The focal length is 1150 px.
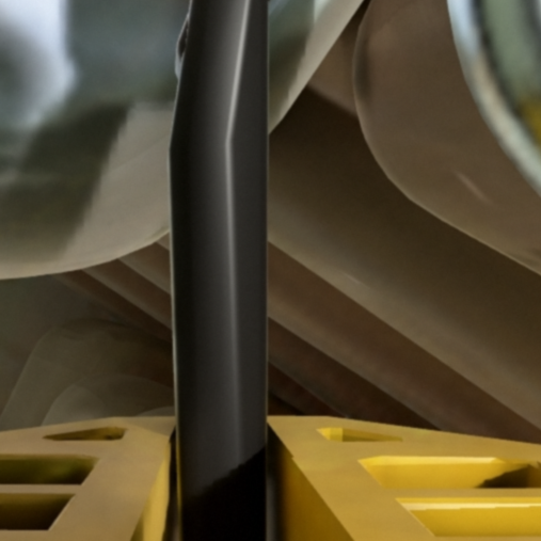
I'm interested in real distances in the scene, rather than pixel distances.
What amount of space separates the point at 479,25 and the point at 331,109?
0.652 feet

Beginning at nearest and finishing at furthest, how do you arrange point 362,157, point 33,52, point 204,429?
point 204,429, point 33,52, point 362,157

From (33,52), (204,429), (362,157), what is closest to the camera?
(204,429)

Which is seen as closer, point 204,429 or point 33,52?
point 204,429

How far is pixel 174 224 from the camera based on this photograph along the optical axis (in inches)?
3.19

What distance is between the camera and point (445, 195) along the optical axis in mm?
243

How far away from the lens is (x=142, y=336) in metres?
0.673

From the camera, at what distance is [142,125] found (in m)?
0.121

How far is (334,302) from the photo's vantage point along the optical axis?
0.413 meters

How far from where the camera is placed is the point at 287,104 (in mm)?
143

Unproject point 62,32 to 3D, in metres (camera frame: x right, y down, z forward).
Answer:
(-0.020, -0.023, 0.111)

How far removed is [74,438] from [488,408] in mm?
366

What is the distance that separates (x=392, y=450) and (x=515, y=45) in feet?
0.101

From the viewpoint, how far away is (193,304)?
0.081 meters

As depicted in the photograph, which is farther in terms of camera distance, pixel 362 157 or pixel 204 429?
pixel 362 157

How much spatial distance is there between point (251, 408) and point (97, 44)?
0.047 metres

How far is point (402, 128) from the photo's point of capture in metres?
0.238

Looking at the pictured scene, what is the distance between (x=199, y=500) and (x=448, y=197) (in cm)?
17.0

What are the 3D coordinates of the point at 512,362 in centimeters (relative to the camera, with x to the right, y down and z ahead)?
(6.8, 2.5, 33.3)

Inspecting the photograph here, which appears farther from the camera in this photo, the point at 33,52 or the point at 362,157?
the point at 362,157

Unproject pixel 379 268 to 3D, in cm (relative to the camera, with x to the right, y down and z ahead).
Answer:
(3.0, -0.1, 32.0)

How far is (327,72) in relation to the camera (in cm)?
28.1
